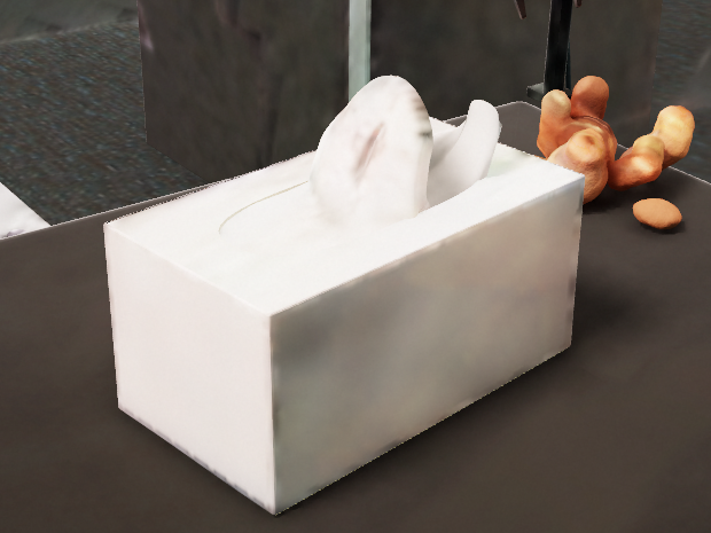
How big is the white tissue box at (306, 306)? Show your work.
Real size ≈ 24.1 cm
Edges: (119, 407), (565, 168)
Size in the image = √((565 − 119)² + (407 − 168)²) = 506 px
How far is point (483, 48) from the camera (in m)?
1.95
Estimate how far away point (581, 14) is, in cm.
205.3
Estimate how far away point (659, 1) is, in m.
2.16
